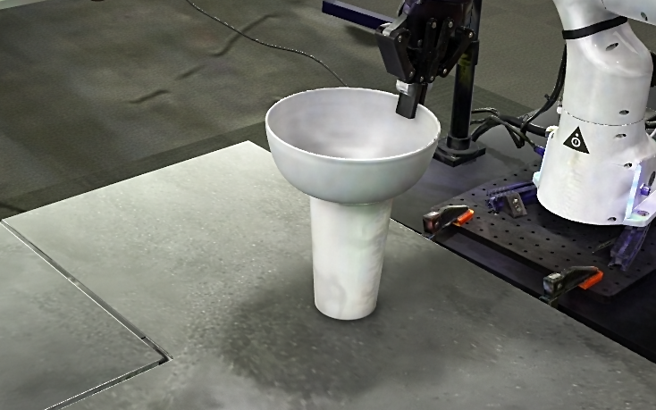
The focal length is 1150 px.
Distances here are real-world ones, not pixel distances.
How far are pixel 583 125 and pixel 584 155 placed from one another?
1.67 inches

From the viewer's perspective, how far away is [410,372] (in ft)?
3.681

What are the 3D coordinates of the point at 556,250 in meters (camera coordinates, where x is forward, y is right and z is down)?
(1.557, 0.308, 0.061)

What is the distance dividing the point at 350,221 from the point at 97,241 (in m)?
0.345

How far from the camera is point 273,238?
4.404 ft

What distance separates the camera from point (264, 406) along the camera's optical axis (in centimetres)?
106.5

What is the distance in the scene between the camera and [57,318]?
3.862 ft

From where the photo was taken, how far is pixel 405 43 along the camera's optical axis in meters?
1.106

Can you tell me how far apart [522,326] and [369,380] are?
0.193 meters

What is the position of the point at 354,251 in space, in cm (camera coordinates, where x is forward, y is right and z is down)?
(115.0, 2.6, 4.6)

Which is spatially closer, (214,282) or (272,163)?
(214,282)

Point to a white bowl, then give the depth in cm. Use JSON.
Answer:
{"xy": [324, 125], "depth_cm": 119.5}

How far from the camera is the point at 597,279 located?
148.4 centimetres

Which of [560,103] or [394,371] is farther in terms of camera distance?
[560,103]

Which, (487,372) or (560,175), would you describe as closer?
(487,372)

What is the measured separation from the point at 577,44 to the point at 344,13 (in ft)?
1.679

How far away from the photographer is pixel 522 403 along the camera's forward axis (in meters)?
1.088

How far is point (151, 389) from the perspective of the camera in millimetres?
1079
